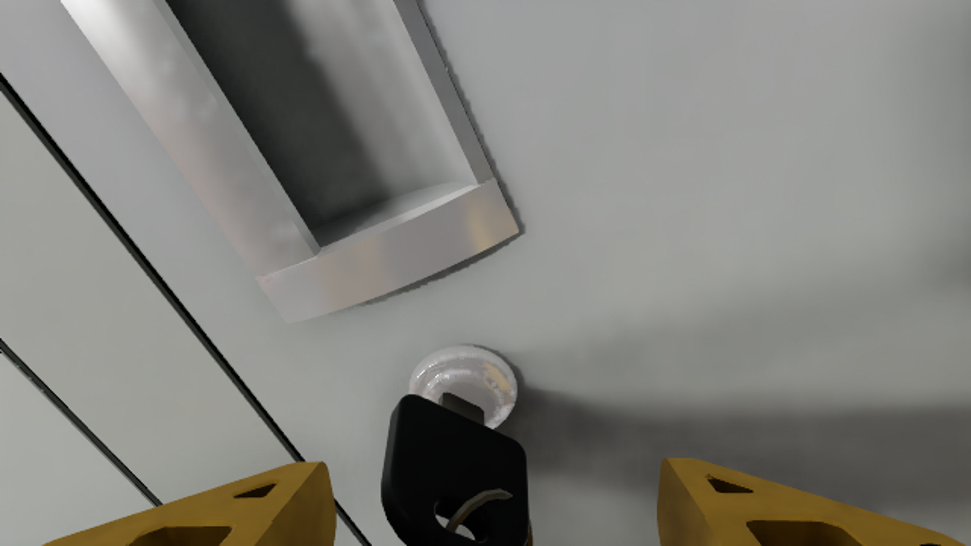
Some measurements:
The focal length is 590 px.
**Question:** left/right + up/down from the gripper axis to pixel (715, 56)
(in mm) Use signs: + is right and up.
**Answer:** (29, 62)

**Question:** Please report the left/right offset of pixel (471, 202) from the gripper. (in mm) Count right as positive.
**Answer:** -4

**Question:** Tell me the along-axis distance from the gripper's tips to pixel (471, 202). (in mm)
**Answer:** 11

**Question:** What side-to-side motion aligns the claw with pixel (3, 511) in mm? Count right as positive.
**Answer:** -98

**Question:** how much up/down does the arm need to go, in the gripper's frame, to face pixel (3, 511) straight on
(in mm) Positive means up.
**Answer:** -24

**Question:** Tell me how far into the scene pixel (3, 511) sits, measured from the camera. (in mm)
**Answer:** 118

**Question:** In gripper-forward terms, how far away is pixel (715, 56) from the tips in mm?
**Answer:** 13

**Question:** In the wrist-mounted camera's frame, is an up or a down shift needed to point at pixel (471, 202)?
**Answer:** up

